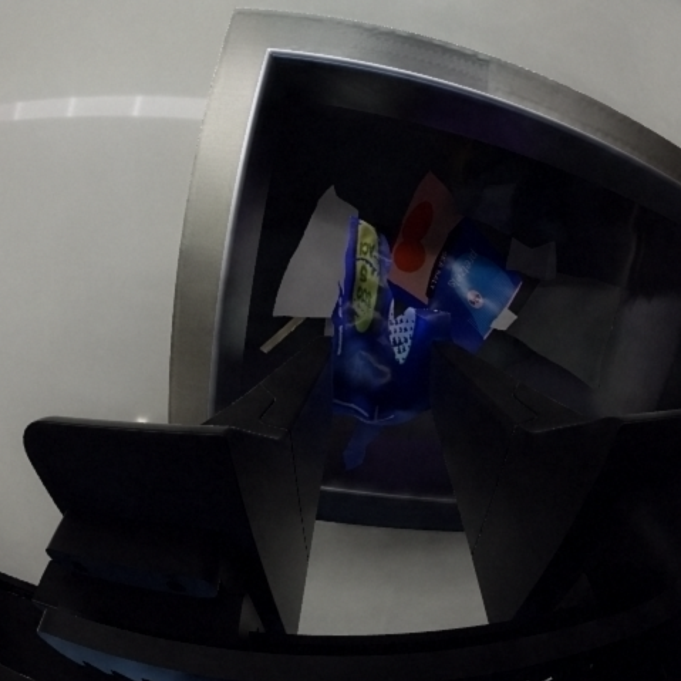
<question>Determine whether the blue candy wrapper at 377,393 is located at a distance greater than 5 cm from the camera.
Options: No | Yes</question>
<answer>Yes</answer>
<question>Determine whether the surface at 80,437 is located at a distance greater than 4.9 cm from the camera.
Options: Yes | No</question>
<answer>No</answer>
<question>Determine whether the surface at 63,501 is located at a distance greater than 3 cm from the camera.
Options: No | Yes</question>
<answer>Yes</answer>
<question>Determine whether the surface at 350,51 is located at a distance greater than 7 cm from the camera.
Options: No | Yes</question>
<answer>Yes</answer>
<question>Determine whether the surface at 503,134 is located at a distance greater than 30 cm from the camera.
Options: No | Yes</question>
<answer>No</answer>
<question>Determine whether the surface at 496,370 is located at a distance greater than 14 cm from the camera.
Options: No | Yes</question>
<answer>No</answer>
